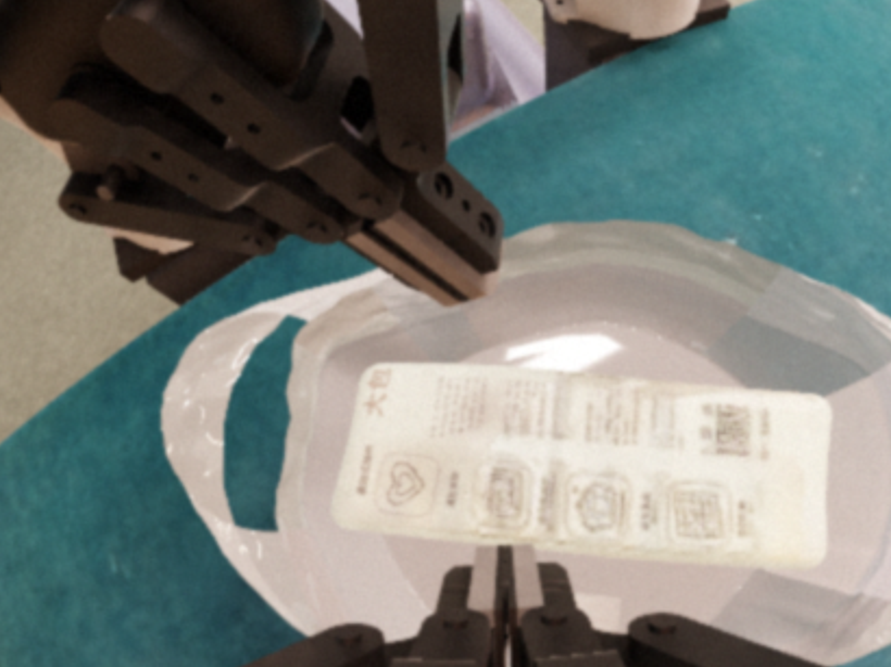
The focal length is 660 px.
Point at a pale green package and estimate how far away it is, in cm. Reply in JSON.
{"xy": [724, 498], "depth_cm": 34.0}
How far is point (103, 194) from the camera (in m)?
0.127
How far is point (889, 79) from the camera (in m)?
0.573
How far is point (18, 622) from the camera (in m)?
0.506
